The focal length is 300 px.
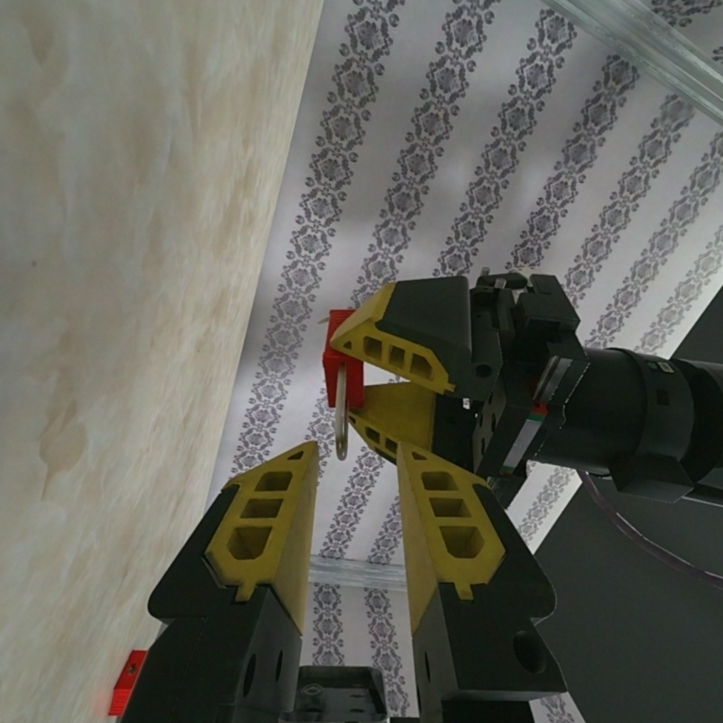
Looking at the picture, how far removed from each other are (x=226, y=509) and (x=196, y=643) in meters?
0.035

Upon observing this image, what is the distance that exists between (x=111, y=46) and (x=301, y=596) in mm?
199

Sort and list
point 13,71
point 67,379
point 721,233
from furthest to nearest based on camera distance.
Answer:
point 721,233, point 67,379, point 13,71

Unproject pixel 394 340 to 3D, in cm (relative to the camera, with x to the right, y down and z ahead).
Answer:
(1.3, -0.8, 11.8)

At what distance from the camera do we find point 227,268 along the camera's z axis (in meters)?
0.317

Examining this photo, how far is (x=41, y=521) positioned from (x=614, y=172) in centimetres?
84.7

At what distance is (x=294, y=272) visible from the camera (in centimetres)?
53.3

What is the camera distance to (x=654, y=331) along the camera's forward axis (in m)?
0.684

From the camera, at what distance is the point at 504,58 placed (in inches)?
18.27

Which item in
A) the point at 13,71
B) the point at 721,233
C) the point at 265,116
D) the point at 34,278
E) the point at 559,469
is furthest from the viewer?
the point at 559,469

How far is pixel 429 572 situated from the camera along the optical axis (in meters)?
0.075

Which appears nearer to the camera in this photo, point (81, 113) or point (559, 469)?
point (81, 113)

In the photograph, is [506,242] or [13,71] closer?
[13,71]

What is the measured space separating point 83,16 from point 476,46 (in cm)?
58.4

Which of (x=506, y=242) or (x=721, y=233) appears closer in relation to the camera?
(x=506, y=242)

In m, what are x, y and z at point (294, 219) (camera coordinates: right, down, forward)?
(-0.114, -0.241, 0.503)

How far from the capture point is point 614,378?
11.6 cm

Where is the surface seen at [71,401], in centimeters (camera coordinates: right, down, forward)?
(-13.2, 1.8, 13.4)

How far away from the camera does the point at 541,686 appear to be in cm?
5.4

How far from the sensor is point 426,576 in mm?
78

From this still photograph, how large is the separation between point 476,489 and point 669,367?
0.313ft

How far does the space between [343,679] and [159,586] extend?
122 mm

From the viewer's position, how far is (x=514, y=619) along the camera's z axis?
0.201ft
